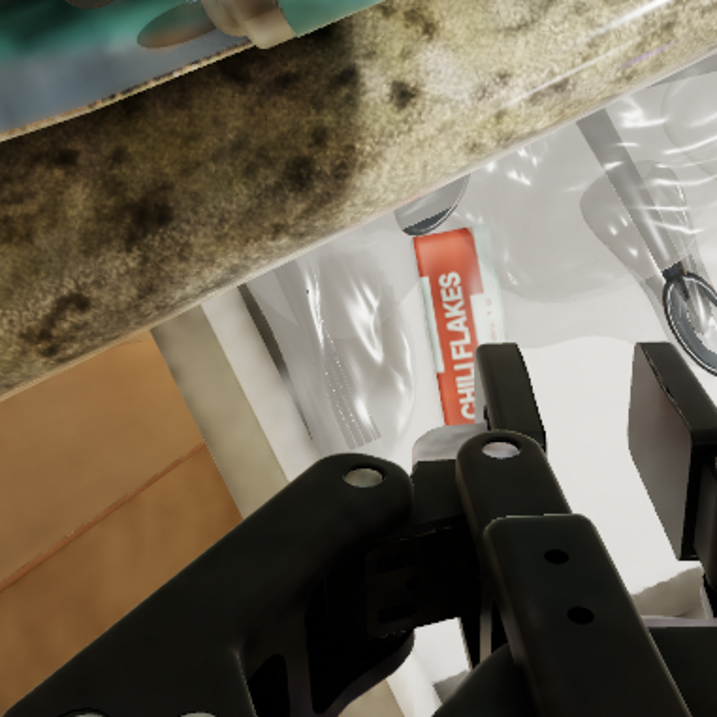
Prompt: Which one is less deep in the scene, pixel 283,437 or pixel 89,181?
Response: pixel 89,181

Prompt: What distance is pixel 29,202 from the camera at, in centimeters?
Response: 19

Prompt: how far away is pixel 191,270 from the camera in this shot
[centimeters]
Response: 19

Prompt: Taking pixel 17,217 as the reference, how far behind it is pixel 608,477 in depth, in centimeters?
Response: 12

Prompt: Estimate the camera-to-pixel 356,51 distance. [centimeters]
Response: 18

